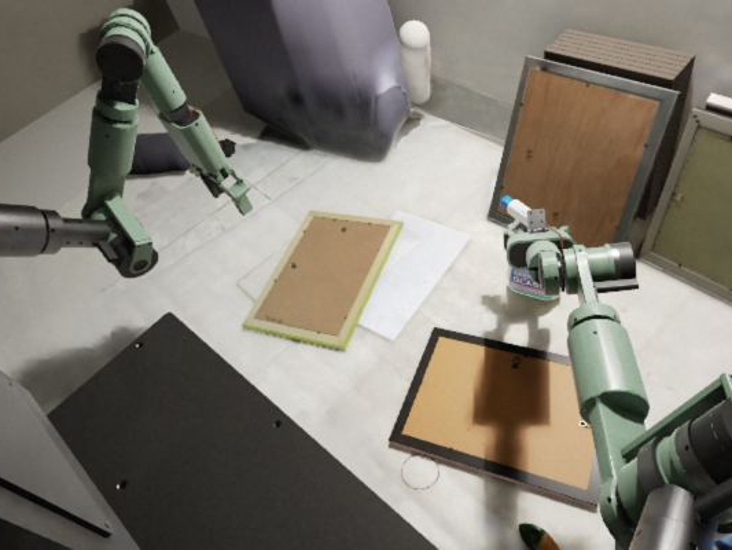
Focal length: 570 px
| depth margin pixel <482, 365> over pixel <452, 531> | 6.2 inches |
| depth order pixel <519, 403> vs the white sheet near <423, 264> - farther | the white sheet near <423, 264> |
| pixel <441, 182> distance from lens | 55.4 inches |
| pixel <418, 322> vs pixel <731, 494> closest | pixel <731, 494> |
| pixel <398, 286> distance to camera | 48.2 inches |
